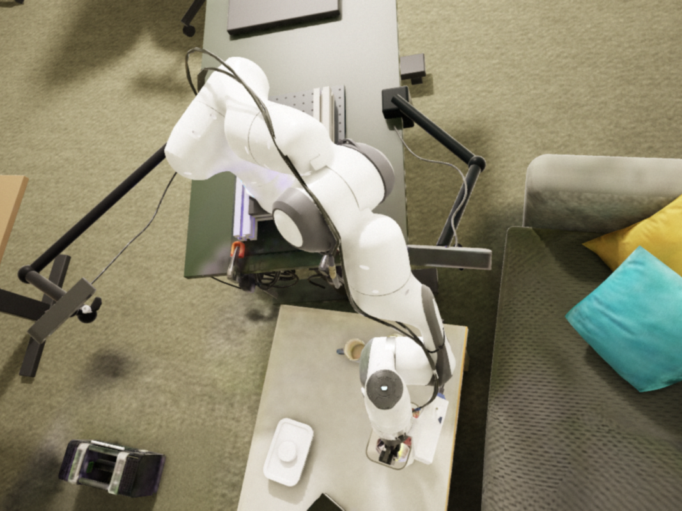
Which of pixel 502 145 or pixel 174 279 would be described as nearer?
pixel 502 145

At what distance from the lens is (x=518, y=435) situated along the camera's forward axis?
1.426 meters

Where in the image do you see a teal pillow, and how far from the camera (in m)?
(672, 345), 1.228 m

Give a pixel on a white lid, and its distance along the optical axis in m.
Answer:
(294, 457), 1.494 m

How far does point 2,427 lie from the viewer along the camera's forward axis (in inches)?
92.25

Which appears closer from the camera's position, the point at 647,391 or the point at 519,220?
the point at 647,391

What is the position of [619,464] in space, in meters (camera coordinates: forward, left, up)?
(1.343, -0.682, -0.511)

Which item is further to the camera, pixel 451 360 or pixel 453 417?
pixel 453 417

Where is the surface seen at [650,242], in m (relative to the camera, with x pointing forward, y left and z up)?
(1.319, -0.746, 0.032)

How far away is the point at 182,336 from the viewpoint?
225.0 cm

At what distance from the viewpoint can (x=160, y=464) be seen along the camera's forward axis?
207.7cm

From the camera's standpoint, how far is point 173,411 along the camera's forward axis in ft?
7.083

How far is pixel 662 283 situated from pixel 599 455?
46.8 centimetres

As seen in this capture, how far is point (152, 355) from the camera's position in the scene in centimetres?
226.1

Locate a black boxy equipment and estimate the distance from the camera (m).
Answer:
(135, 476), 1.943 m

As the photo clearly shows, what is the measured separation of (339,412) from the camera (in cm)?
153.8

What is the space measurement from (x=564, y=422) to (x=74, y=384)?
74.16 inches

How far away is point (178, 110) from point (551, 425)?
2093 millimetres

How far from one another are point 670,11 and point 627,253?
131.8 cm

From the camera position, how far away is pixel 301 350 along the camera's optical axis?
1.625 metres
